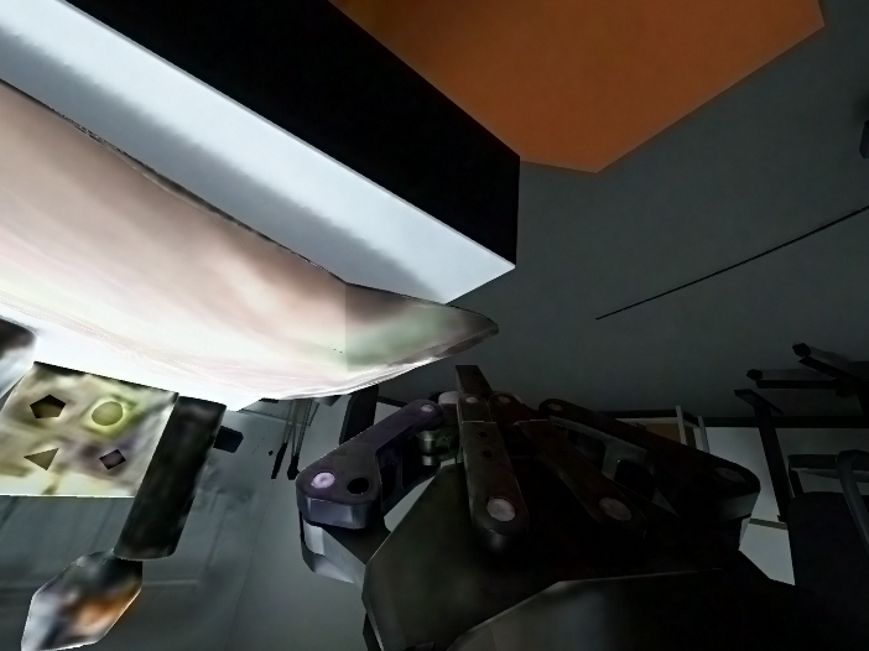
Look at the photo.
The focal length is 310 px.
Prompt: Estimate the distance between the fingertips and pixel (16,359).
Options: 46.3in | 100.2in | 21.4in | 9.9in
Response: 9.9in

